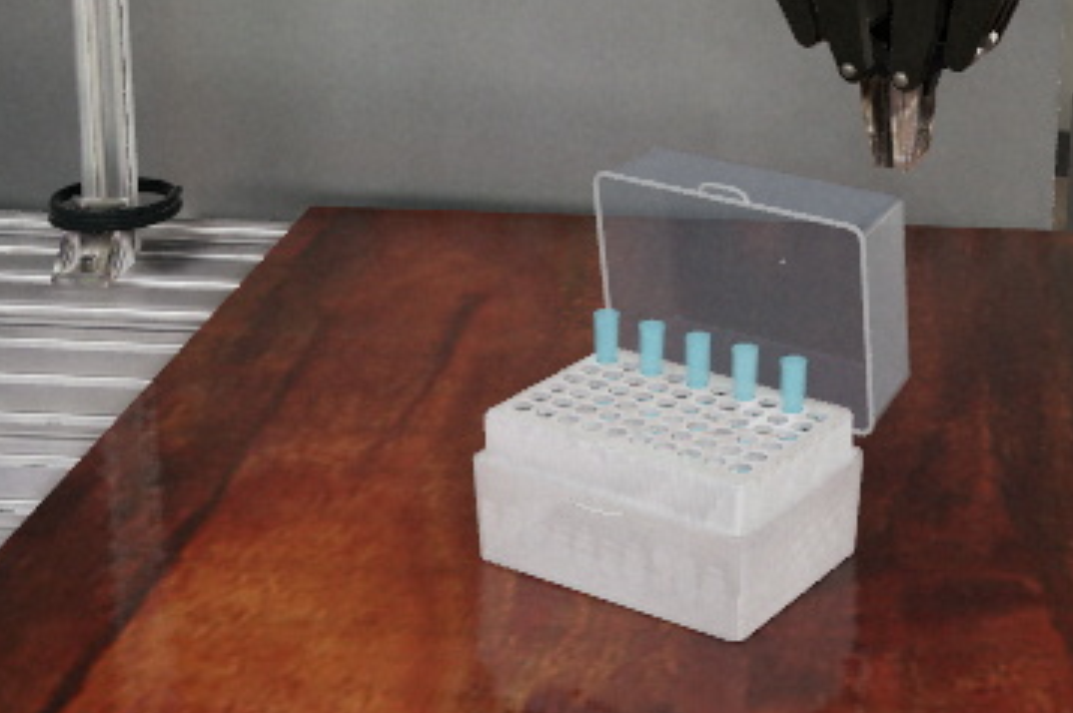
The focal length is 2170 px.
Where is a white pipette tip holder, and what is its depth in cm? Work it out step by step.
Position in the image: (687, 528)
Opposite edges: (629, 607), (770, 171)
Size in pixels = sqrt((770 - 629)**2 + (607 - 171)**2) = 458 px
Actual size ~ 16.8 cm
Depth = focal length * actual size / size in pixels = 2170 * 16.8 / 458 = 79.6 cm
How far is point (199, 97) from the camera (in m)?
1.176
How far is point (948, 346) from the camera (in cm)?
101.7
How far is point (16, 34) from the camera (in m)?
1.168
